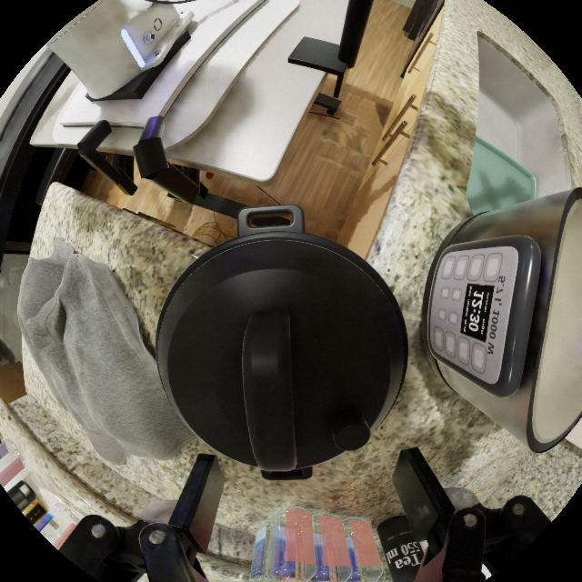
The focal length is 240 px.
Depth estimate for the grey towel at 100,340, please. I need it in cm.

22.8 centimeters

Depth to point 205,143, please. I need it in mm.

252 millimeters

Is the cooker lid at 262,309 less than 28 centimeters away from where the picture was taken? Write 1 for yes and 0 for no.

1

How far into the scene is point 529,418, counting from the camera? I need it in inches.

3.6 inches

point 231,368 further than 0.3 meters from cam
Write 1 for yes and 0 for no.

0

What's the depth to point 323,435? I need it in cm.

18.4 centimeters

